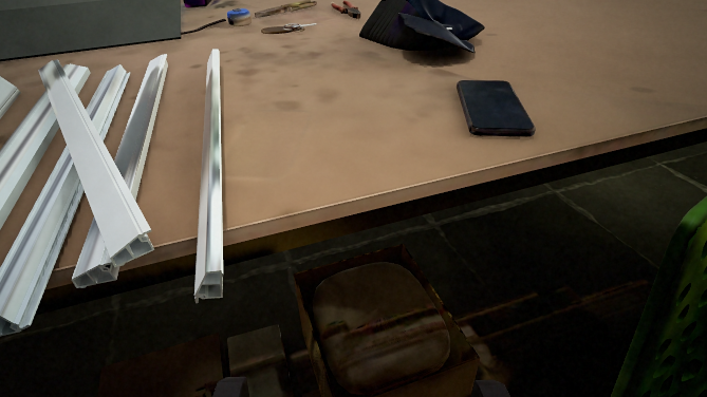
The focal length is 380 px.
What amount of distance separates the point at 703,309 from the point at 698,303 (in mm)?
23

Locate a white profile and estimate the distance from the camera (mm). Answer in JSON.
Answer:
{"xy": [17, 308], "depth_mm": 243}

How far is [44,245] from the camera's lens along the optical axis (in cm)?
28.9

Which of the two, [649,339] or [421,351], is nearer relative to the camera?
[649,339]

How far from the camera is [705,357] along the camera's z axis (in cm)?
42.1

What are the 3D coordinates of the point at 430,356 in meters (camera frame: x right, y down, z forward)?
(0.149, 0.309, 0.746)

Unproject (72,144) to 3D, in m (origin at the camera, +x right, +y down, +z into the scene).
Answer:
(-0.286, -0.055, 0.375)

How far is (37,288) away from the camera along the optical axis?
0.870 feet

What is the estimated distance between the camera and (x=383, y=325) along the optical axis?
2.559 feet

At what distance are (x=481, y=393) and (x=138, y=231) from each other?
9.58 inches

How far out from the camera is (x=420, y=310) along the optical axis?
2.666 ft

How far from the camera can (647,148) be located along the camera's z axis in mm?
500

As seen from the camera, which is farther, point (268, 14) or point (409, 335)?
point (268, 14)

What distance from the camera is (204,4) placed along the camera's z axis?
39.17 inches

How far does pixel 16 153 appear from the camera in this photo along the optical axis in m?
0.39

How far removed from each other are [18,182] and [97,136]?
88mm

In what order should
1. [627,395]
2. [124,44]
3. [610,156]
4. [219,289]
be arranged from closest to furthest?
[219,289], [627,395], [610,156], [124,44]

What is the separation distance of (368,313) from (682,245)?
0.60 meters

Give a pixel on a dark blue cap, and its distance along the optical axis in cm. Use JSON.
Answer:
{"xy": [399, 13], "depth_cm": 66.0}
